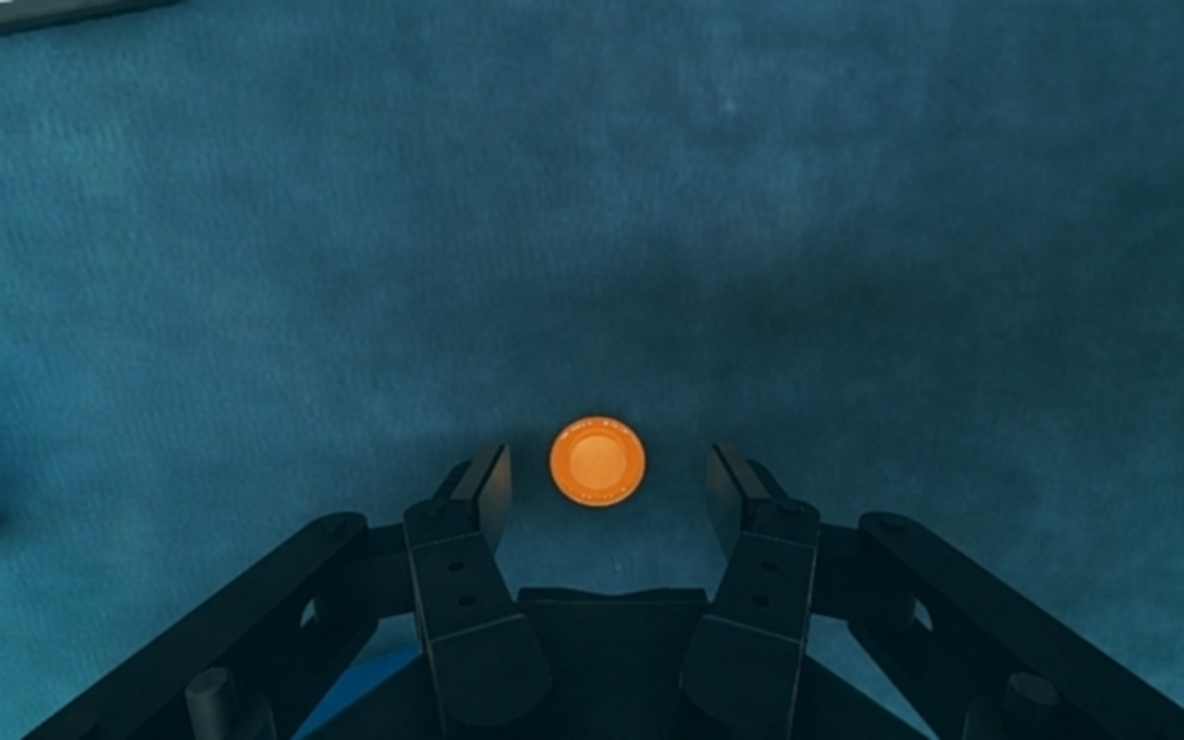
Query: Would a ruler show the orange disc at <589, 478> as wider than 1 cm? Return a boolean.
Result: True
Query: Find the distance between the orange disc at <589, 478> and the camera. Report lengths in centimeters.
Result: 16.7 cm.
